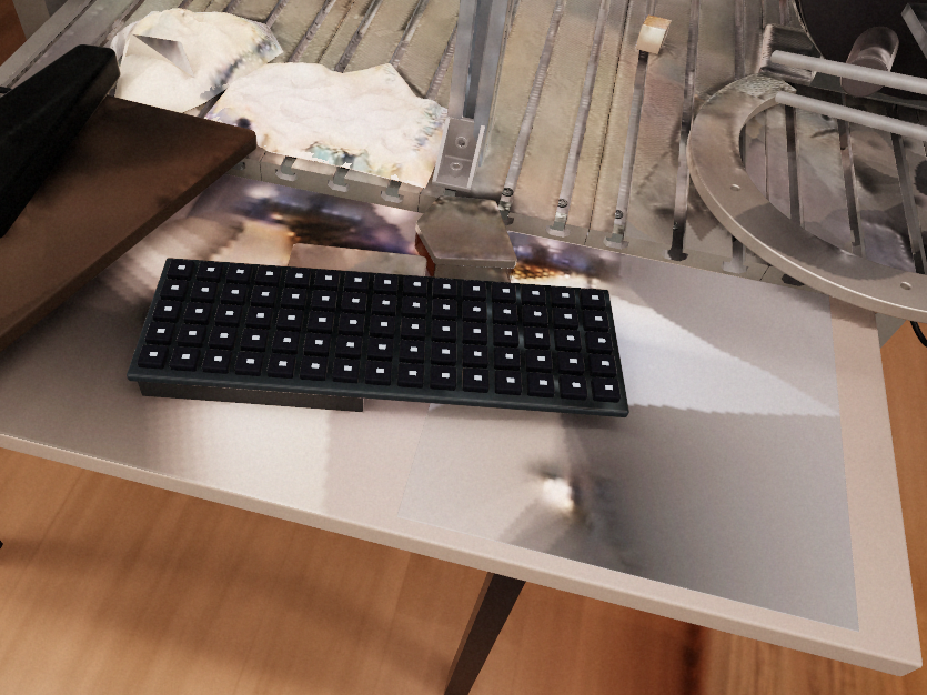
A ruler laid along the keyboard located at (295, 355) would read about 11.0 inches.
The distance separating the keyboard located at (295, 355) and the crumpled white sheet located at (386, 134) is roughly 8.9 inches.
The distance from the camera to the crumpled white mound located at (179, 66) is 22.2 inches.
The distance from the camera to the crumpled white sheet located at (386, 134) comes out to 21.8 inches.
